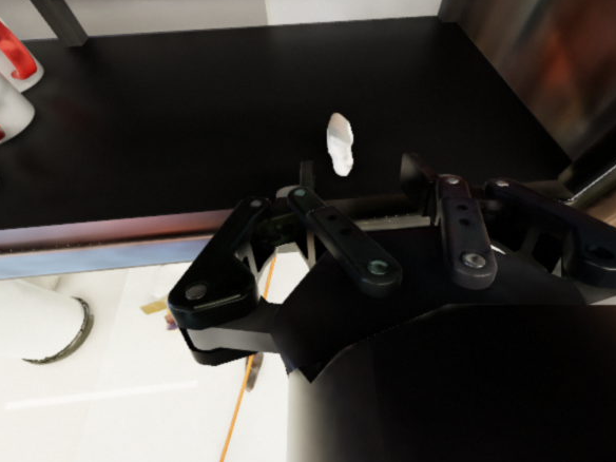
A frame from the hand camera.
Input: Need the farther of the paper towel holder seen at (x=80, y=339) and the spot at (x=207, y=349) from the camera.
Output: The paper towel holder seen at (x=80, y=339).
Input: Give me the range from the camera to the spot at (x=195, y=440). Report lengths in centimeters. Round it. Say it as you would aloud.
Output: Seventy-one centimetres.
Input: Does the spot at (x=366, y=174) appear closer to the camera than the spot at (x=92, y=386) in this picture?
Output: Yes.
